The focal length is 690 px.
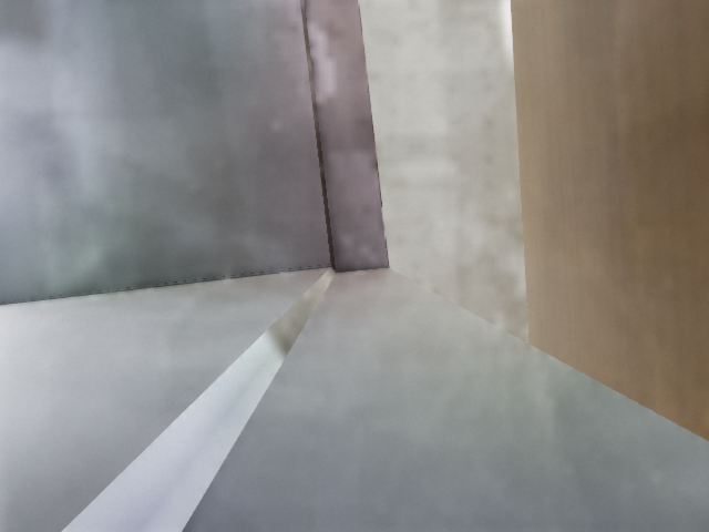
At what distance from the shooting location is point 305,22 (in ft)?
1.731

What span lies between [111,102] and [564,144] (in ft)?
1.114

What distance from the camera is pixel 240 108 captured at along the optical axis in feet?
1.726

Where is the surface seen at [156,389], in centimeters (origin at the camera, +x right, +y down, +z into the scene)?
(-2.2, 1.4, 7.7)

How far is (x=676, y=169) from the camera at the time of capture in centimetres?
33.0

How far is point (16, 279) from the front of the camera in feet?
1.735

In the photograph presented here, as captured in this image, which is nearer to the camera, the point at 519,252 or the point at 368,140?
the point at 368,140

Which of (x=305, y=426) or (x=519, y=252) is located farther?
(x=519, y=252)

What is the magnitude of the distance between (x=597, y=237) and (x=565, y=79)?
0.125 m

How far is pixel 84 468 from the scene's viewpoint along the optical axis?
4.8 cm

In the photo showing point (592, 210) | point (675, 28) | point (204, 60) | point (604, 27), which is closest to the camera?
point (675, 28)

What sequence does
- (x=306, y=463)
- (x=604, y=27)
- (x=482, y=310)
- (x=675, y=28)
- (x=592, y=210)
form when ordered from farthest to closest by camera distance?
(x=482, y=310) → (x=592, y=210) → (x=604, y=27) → (x=675, y=28) → (x=306, y=463)

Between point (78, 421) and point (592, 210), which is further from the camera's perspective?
point (592, 210)

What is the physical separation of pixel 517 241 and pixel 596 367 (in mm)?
223

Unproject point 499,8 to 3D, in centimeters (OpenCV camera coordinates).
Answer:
(13.9, -24.8, 66.5)

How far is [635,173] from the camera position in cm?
37.7

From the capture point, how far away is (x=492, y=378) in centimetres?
8.8

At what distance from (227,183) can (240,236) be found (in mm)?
42

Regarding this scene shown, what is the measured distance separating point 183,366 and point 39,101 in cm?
50.4

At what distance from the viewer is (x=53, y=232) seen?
52.8 centimetres

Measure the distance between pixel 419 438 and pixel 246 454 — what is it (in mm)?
16

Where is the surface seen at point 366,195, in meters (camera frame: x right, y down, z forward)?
(0.009, -0.054, 0.534)

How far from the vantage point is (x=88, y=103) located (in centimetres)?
52.5
